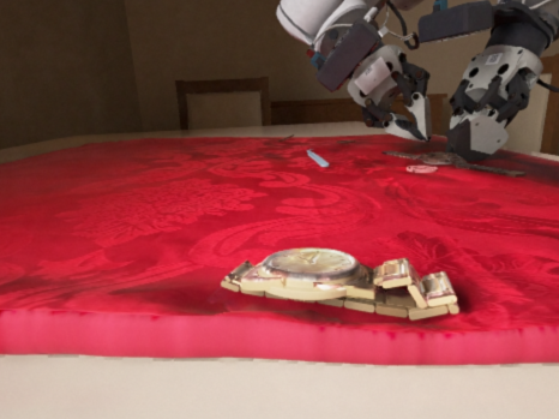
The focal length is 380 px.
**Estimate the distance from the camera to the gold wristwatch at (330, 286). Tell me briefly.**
Close to 128 mm.

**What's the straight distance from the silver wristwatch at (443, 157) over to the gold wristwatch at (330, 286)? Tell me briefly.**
About 343 mm.

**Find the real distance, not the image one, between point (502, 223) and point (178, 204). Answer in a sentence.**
I'd say 235 mm.

